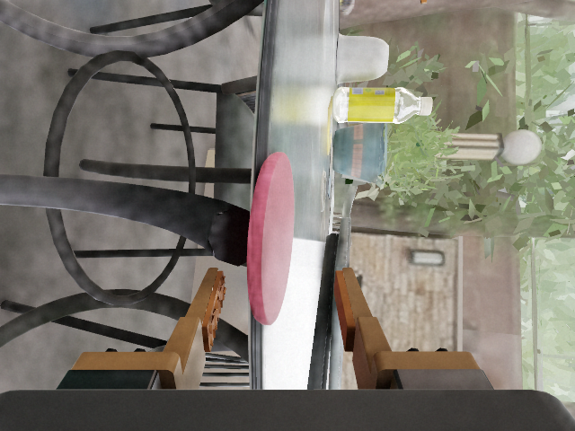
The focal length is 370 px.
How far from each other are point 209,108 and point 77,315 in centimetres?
125.7

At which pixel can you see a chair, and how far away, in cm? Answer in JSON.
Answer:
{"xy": [160, 345], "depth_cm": 73.9}

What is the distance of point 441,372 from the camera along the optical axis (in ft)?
0.311

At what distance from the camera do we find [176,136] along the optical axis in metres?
1.619

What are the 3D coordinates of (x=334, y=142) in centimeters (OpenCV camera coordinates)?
(10.3, -16.1, 81.1)

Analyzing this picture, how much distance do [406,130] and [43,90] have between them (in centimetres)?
88.0

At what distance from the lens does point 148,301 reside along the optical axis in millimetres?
640

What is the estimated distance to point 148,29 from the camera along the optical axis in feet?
4.446

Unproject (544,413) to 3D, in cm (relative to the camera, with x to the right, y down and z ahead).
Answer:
(5.6, 4.3, 8.0)

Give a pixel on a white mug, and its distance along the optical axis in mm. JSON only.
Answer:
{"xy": [354, 63], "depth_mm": 699}

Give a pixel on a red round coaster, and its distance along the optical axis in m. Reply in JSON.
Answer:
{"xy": [272, 288], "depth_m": 0.182}

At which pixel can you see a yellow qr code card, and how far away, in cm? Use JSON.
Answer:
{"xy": [328, 122], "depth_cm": 57.8}

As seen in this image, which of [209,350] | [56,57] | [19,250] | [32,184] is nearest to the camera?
[209,350]

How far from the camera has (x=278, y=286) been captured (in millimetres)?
199

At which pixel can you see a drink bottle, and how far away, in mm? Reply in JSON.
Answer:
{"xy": [355, 108], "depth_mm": 672}

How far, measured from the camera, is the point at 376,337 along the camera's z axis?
0.384ft

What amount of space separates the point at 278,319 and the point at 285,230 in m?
0.073

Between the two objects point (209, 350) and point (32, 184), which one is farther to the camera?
point (32, 184)

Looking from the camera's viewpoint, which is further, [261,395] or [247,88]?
[247,88]

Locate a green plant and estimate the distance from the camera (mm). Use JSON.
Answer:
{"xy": [376, 162], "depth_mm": 776}

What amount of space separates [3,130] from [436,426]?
3.334 feet

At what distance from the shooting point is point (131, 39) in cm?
56.3

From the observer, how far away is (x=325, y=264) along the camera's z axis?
2.168 feet
